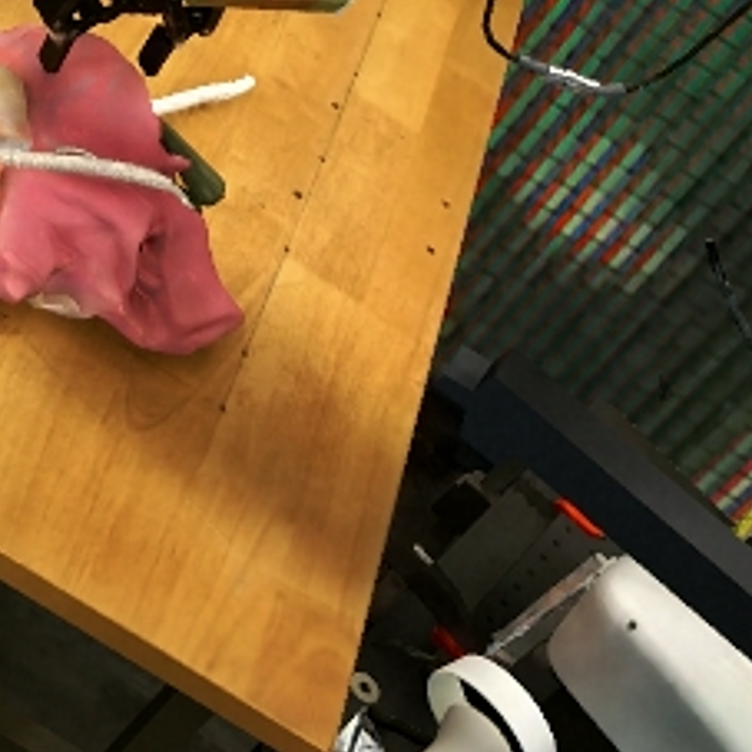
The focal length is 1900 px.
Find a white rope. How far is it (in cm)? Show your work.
Location: (57, 167)
Edge pixels: (2, 149), (181, 190)
Apparent size = √((181 − 2)² + (190 − 149)²) = 184 px
Physical size ≈ 13.0 cm
Depth = focal length × physical size / apparent size = 1900 × 13.0 / 184 = 134.2 cm
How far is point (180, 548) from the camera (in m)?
1.22
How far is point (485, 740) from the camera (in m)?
1.16
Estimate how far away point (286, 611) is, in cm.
123.2
